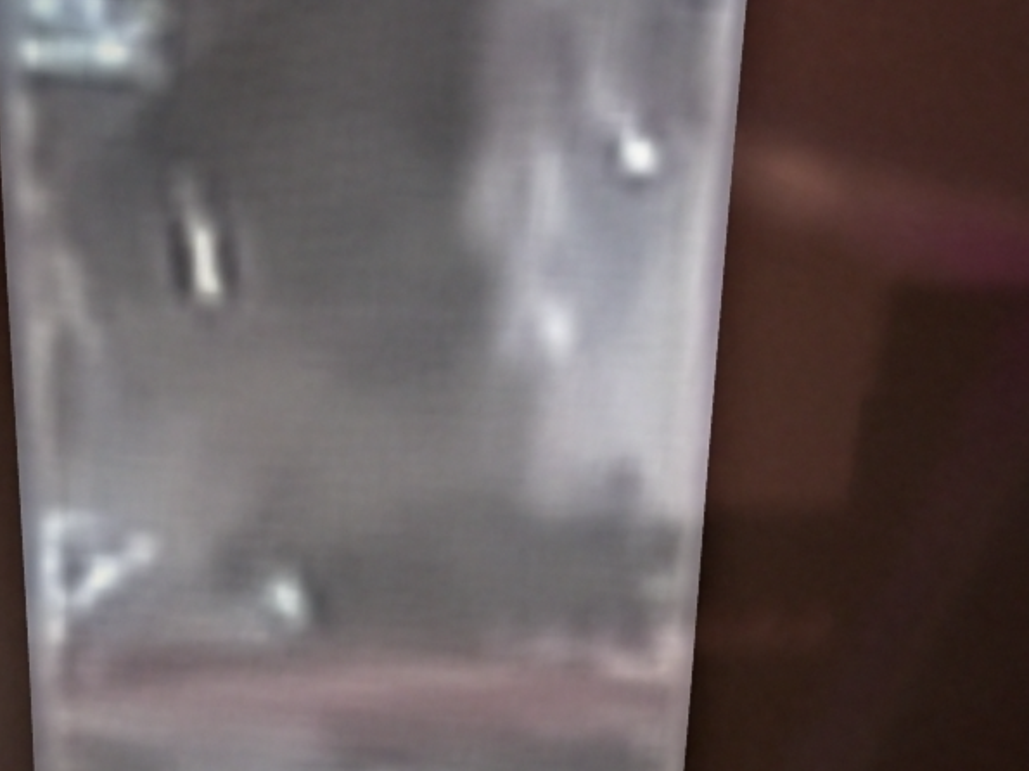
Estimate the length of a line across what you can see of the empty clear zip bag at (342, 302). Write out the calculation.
Physical size ≈ 4.8 cm
Edges: (9, 302), (721, 302)
Size in pixels = 721 − 9 = 712 px
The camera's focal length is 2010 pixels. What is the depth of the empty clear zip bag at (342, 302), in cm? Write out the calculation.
Depth = focal length × physical size / size in pixels = 2010 × 4.8 / 712 = 13.6 cm
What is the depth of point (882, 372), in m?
0.142
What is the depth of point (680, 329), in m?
0.137
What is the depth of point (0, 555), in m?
0.143
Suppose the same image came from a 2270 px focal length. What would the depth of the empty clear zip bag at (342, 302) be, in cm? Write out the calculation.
Depth = focal length × physical size / size in pixels = 2270 × 4.8 / 712 = 15.3 cm
